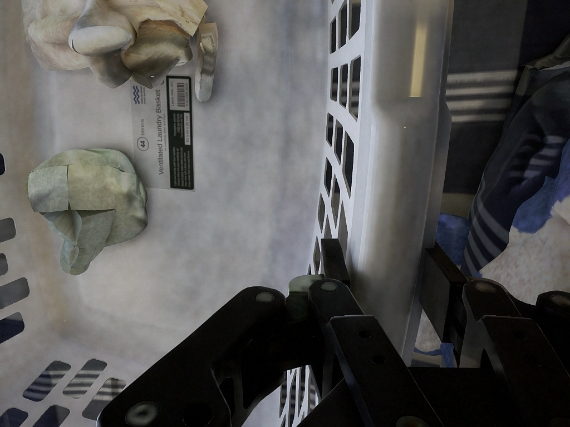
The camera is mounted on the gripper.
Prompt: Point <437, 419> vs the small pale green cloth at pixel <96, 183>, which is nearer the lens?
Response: point <437, 419>

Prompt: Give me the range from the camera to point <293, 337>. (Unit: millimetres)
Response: 122

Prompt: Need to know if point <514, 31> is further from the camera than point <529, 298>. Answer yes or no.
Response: yes

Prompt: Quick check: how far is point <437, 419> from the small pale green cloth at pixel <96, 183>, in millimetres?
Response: 368

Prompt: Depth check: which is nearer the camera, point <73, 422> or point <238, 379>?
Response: point <238, 379>

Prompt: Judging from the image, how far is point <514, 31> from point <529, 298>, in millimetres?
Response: 239

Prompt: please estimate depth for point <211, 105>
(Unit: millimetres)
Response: 399

